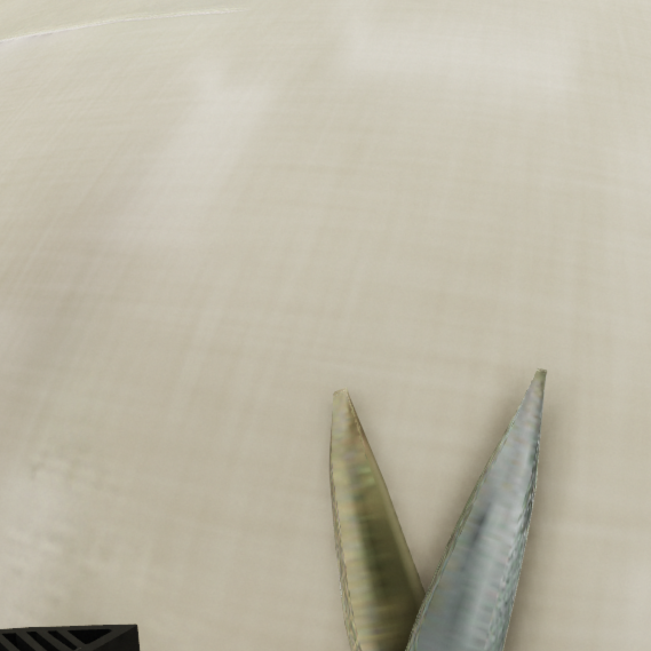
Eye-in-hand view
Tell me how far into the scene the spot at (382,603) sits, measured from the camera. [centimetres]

The spot at (382,603) sits about 10 cm away.

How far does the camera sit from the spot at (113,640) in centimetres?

That's 5 cm.

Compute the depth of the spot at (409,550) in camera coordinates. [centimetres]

It's about 11 cm away.

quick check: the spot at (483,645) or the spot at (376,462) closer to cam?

The spot at (483,645), it seems.

